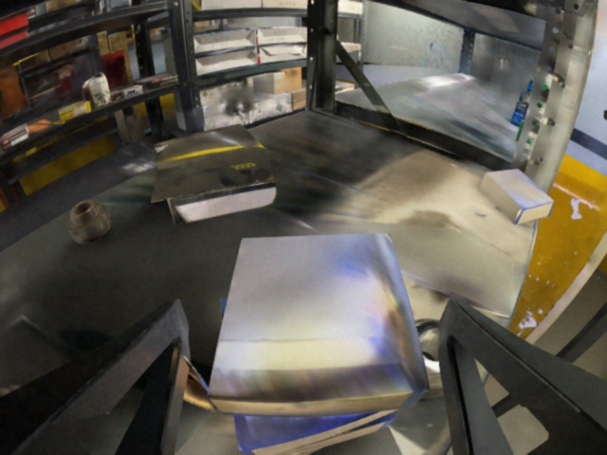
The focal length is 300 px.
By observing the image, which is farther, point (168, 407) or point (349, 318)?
point (349, 318)

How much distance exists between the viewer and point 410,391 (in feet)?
0.237

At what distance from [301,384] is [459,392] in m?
0.049

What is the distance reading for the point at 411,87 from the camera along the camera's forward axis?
659 mm

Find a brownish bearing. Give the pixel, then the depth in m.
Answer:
[82,221], 0.227 m

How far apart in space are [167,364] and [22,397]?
0.050 metres

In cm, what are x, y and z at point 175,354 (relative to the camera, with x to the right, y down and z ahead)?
(-4.1, 4.1, 8.4)

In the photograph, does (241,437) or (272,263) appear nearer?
(241,437)

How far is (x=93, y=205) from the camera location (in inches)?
9.32

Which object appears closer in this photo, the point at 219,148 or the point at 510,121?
the point at 219,148

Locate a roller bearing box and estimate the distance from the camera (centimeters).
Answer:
(290, 328), 9.3 centimeters

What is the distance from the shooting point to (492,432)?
0.063m

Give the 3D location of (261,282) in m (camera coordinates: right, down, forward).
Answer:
(-0.016, 0.020, 0.110)

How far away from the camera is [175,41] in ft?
2.338

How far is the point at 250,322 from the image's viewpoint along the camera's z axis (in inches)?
3.76

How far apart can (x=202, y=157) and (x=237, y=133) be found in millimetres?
62

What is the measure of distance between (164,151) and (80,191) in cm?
85.1

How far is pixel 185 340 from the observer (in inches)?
3.48

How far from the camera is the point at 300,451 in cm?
10.5
